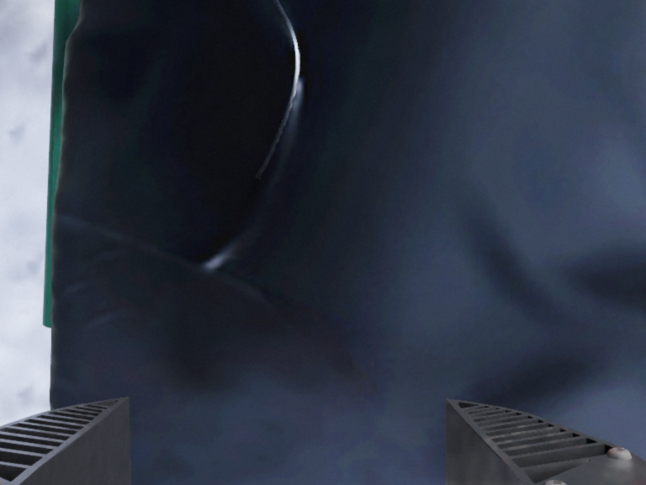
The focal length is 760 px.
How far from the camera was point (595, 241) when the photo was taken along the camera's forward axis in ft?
0.683

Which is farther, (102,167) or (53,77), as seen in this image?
(53,77)

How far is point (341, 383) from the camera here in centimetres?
21.3

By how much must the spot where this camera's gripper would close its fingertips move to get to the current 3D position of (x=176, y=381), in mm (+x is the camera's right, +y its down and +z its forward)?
(-36, -7, 45)

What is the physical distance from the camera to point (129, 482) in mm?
168

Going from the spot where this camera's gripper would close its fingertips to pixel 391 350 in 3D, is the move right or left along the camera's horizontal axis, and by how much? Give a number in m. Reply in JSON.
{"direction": "right", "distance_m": 0.026}

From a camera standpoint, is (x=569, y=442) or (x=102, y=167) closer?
(x=569, y=442)

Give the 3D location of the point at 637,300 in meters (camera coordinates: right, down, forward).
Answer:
(0.088, 0.016, 0.213)

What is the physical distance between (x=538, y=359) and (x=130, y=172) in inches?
4.97

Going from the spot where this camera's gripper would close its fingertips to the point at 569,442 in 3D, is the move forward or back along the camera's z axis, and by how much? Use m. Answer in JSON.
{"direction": "back", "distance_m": 0.043}

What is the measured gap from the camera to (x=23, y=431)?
144 millimetres

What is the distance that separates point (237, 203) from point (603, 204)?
0.328ft

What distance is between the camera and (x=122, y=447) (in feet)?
0.536

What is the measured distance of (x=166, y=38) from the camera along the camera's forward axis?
0.716ft

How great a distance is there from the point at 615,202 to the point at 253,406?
0.382 ft

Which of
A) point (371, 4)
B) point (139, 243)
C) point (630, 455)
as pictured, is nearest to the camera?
point (630, 455)

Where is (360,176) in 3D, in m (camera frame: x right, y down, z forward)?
(0.010, -0.017, 0.202)

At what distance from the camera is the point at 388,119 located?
19.9 cm

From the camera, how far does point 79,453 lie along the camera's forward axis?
13.9cm

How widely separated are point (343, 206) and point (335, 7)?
0.172 feet

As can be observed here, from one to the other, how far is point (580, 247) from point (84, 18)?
0.537 feet

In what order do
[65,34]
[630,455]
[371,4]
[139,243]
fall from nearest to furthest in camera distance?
[630,455] < [371,4] < [139,243] < [65,34]

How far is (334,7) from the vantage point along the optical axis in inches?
7.89

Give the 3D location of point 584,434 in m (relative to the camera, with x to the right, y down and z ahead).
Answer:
(0.048, 0.036, 0.141)

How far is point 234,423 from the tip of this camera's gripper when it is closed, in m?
0.047

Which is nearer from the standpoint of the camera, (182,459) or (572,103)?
(572,103)

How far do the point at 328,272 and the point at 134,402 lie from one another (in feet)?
0.245
